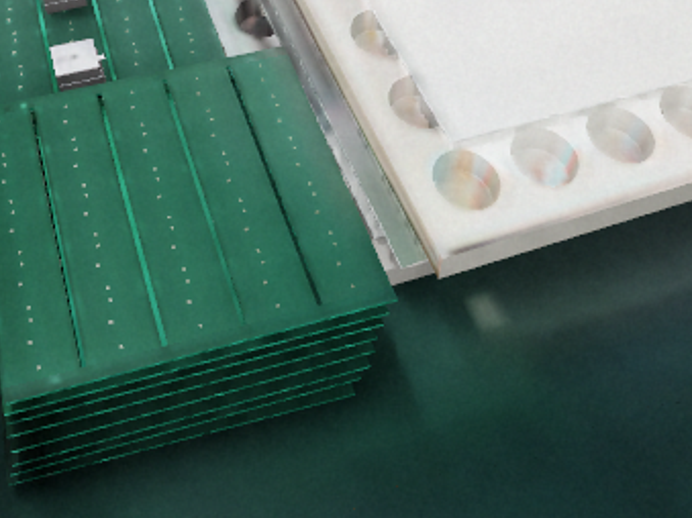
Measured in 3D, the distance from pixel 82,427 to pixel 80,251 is 0.053 m.
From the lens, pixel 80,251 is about 0.264 m away.
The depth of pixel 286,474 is 0.284 m.
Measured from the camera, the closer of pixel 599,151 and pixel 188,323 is pixel 188,323.
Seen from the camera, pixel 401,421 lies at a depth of 0.296 m.
